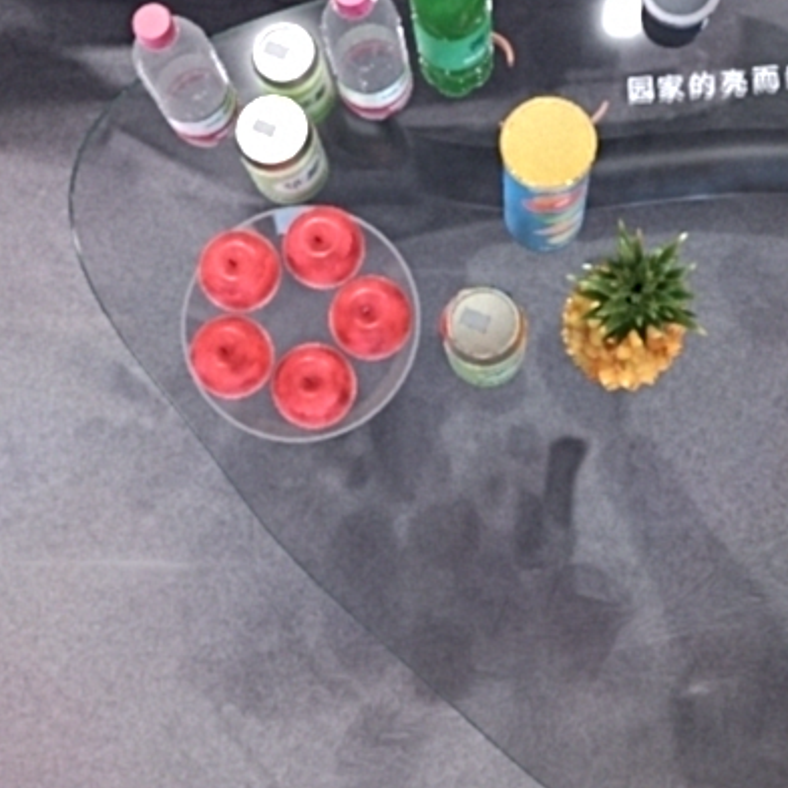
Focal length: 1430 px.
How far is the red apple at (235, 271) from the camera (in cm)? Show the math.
Actual span ≈ 6.9 cm
Edge pixels: (199, 271), (280, 271)
Span in pixels = 280 - 199 = 81 px
Depth = focal length · actual span / span in pixels = 1430 · 6.9 / 81 = 121.8 cm
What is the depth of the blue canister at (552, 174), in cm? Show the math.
Actual span ≈ 6.6 cm
Edge pixels: (505, 174), (588, 174)
Span in pixels = 588 - 505 = 83 px
Depth = focal length · actual span / span in pixels = 1430 · 6.6 / 83 = 113.7 cm
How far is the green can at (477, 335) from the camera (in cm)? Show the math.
Actual span ≈ 6.5 cm
Edge pixels: (442, 335), (524, 335)
Span in pixels = 524 - 442 = 82 px
Depth = focal length · actual span / span in pixels = 1430 · 6.5 / 82 = 113.4 cm
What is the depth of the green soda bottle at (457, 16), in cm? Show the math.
Actual span ≈ 6.2 cm
Edge pixels: (414, 18), (490, 15)
Span in pixels = √((490 - 414)² + (18 - 15)²) = 76 px
Depth = focal length · actual span / span in pixels = 1430 · 6.2 / 76 = 116.7 cm
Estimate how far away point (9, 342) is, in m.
1.672
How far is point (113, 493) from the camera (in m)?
1.618
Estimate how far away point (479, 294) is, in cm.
113.8
